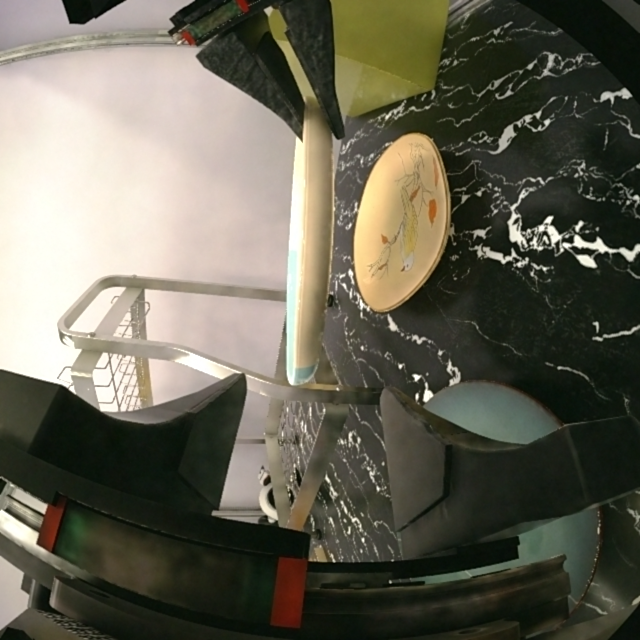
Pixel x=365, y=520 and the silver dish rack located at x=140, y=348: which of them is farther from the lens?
pixel x=365, y=520
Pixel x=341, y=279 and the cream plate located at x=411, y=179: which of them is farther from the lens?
pixel x=341, y=279
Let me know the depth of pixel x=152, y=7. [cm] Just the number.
33.6
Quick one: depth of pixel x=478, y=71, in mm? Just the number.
223
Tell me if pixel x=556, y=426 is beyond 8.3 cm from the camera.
Yes.
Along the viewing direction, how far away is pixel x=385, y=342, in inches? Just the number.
15.3
